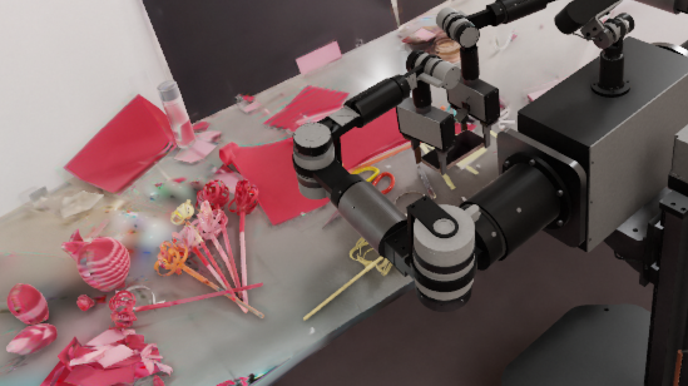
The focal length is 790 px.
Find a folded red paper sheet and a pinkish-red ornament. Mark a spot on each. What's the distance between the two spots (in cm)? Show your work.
Folded red paper sheet: pixel (118, 159), depth ~ 222.8 cm
Pinkish-red ornament: pixel (19, 305), depth ~ 174.8 cm
Difference across the image ~ 31.0 cm
Depth difference = 222.8 - 174.8 = 48.0 cm
Total distance = sqrt(difference across the image**2 + depth difference**2) = sqrt(31.0**2 + 48.0**2) = 57.1 cm
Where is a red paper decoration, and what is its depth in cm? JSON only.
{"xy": [124, 316], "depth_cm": 171.0}
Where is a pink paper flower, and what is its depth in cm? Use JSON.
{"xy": [192, 246], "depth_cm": 189.9}
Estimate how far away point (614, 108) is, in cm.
140.1
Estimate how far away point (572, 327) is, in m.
2.114
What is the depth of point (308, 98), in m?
2.388
